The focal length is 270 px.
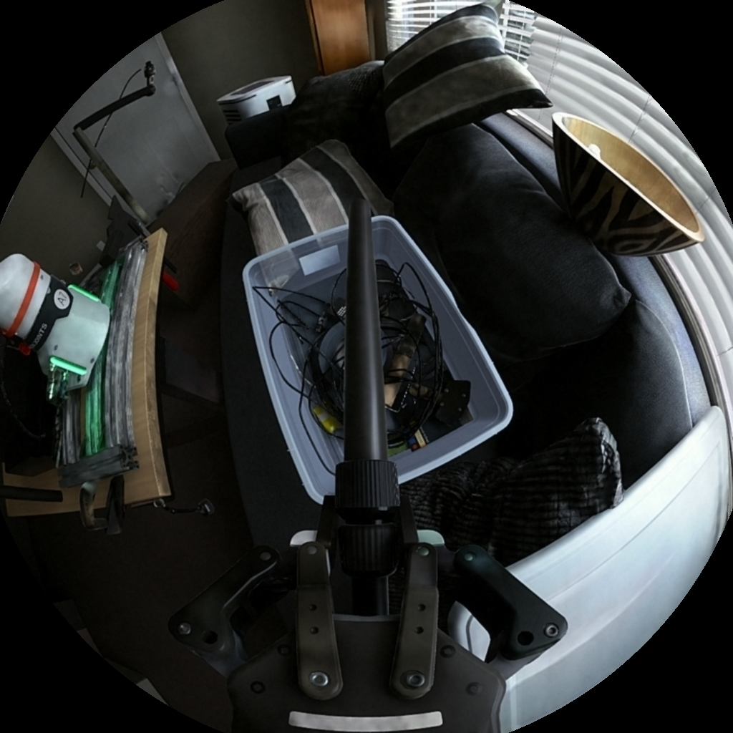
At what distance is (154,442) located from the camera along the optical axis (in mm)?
316

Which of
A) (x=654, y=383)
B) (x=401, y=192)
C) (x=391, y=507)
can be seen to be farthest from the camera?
(x=401, y=192)

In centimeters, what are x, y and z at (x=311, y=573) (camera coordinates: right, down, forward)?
(-2.1, 7.8, 8.0)

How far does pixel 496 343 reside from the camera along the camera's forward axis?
1.536 ft

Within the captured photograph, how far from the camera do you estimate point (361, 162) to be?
90.2 cm

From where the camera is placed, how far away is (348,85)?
541mm

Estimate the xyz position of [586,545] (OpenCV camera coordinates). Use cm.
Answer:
(21.5, 17.5, 16.1)

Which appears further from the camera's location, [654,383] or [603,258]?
[603,258]

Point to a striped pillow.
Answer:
[436,85]

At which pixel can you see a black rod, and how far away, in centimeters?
(371,481), 12.0 centimeters

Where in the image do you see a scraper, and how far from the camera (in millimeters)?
(449, 409), 532 millimeters

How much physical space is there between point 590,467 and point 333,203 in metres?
0.747

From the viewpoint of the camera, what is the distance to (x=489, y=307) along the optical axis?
1.378 feet

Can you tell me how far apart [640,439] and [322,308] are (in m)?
0.721

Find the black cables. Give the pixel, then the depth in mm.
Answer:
(337, 309), 639 mm

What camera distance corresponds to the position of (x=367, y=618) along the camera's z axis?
6.3 centimetres

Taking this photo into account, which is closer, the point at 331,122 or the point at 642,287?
the point at 642,287

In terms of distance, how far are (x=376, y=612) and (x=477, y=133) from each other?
0.755m

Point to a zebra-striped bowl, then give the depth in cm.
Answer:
(618, 222), 21.2 cm

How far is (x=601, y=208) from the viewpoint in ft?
0.728

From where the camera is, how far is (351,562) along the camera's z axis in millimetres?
104

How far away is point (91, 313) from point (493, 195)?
2.342 ft
